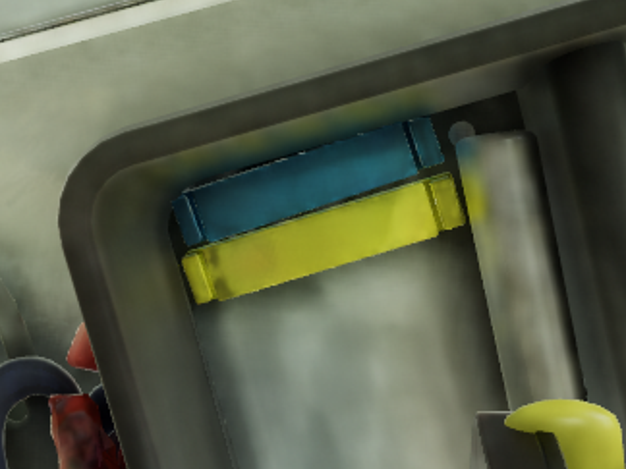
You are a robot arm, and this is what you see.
### From this vantage point, how far off is the teal clip at (207, 207) (cm)? Spell it out.
Thirty-seven centimetres.

### From this vantage point, how far off is the yellow clip at (385, 220) (cm)? Spell it out.
Thirty-seven centimetres.

### Let me know whether the yellow clip at (385, 220) exceeds 3 centimetres in width.
Nope.

